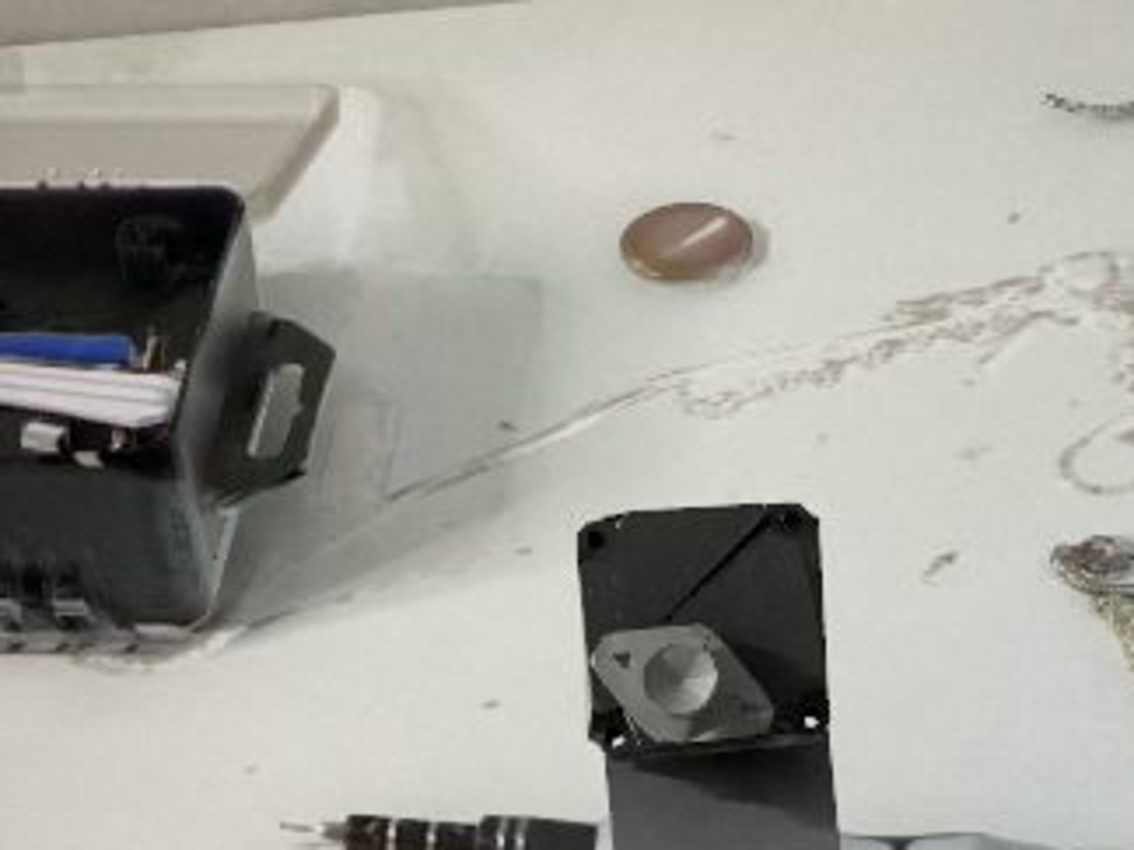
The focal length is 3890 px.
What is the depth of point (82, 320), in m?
0.765
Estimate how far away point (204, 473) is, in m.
0.728
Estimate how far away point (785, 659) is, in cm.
41.1
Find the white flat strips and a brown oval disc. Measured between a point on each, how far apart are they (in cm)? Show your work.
White flat strips: pixel (89, 383), depth: about 71.8 cm
Brown oval disc: pixel (708, 239), depth: about 82.1 cm
Gap across the image: about 11.6 cm
Depth gap = 82.1 - 71.8 = 10.3 cm
Distance = sqrt(gap across the image^2 + depth gap^2) = sqrt(11.6^2 + 10.3^2) = 15.5 cm
